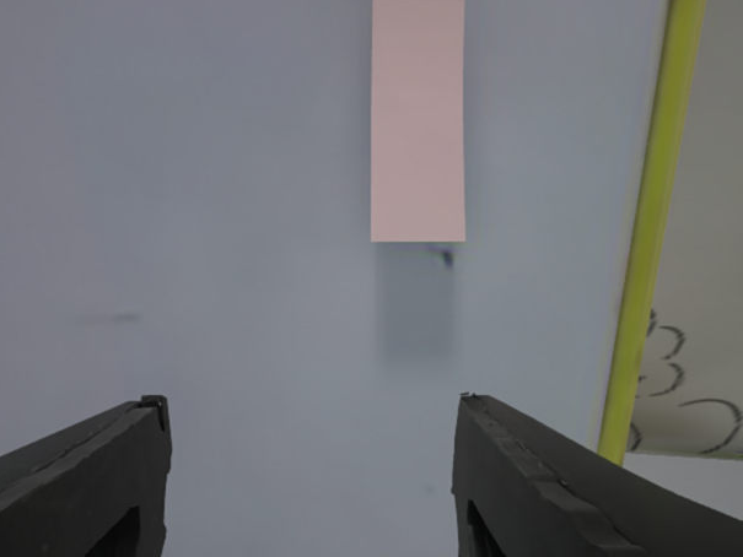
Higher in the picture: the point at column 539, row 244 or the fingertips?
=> In the picture, the point at column 539, row 244 appears higher than the fingertips.
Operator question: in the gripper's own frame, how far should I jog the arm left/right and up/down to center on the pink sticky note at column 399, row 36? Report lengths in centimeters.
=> It's 1.6 cm right and 4.6 cm up.
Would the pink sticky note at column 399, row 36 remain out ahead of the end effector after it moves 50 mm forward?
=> Yes.
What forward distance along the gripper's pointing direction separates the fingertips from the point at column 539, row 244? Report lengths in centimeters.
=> Estimated 7.5 cm.
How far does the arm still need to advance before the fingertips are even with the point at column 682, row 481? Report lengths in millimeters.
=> 189 mm in the pointing direction.
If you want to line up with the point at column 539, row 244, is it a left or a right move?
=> Right!
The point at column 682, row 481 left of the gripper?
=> No.
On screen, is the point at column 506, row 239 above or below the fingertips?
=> In the 2D image, the point at column 506, row 239 is above the fingertips.
